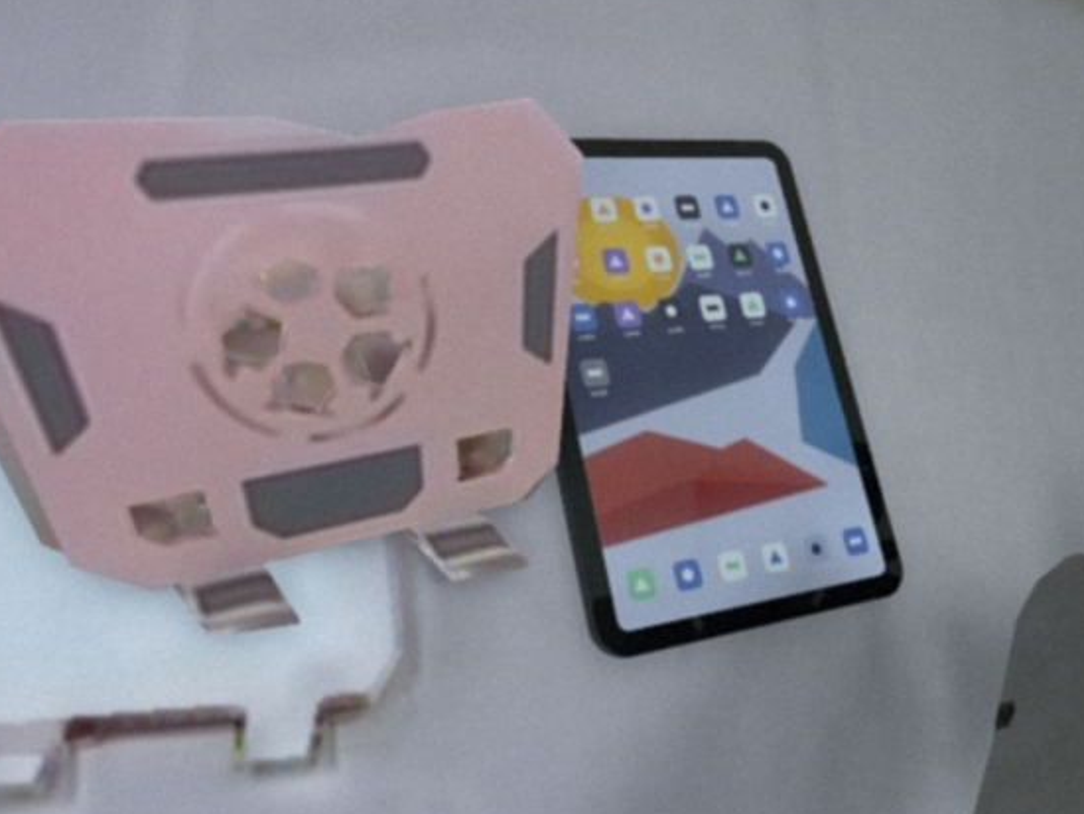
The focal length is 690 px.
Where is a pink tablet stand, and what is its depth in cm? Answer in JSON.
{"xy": [85, 326], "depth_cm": 15.9}
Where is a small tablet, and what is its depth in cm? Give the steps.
Pixel: (722, 501)
Edge pixels: (637, 140), (752, 628)
Size in pixels = √((752 - 637)² + (628 - 140)²) = 501 px
True size ≈ 20.2 cm
Depth = focal length × true size / size in pixels = 690 × 20.2 / 501 = 27.8 cm
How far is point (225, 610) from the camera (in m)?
0.204
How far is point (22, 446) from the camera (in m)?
0.167
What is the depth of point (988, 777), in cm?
14.6
